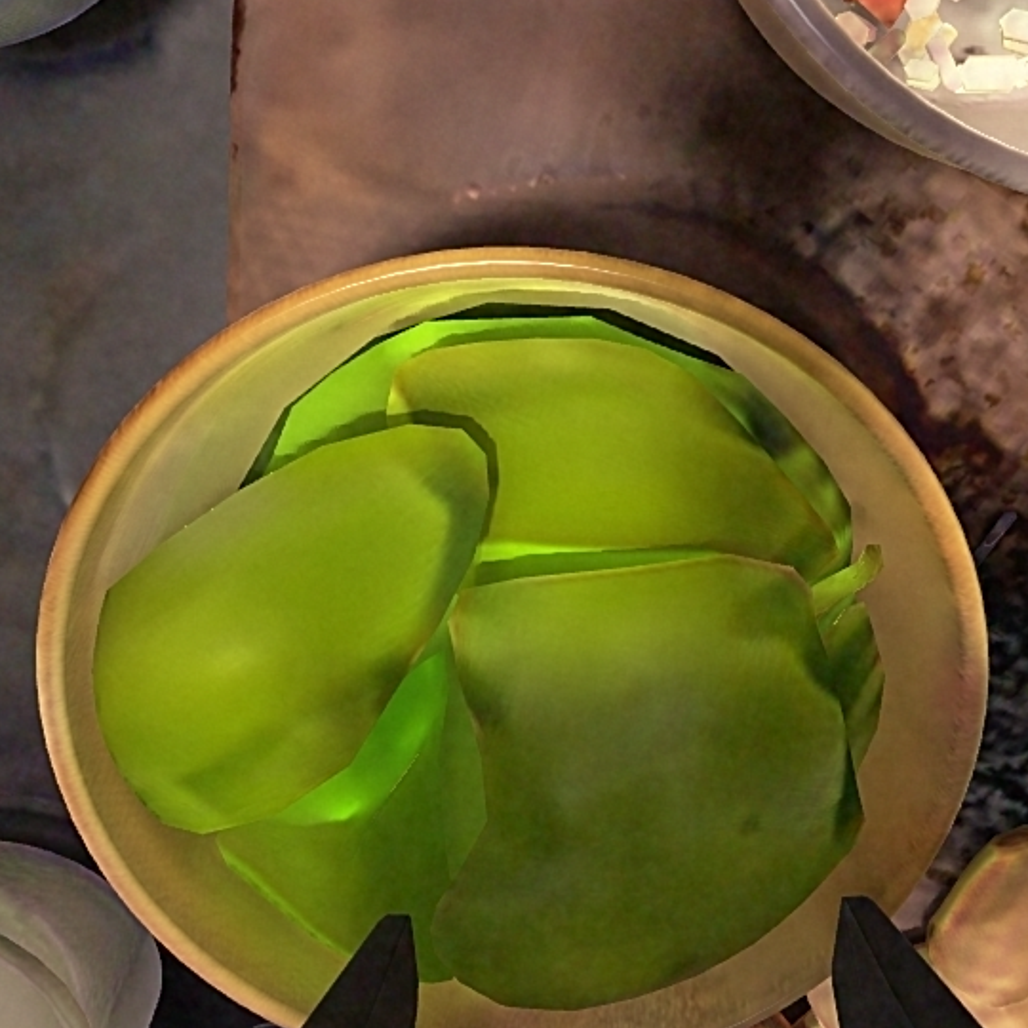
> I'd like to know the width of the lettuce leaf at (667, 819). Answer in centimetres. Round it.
5cm.
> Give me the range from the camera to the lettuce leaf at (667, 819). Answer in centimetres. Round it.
11cm.
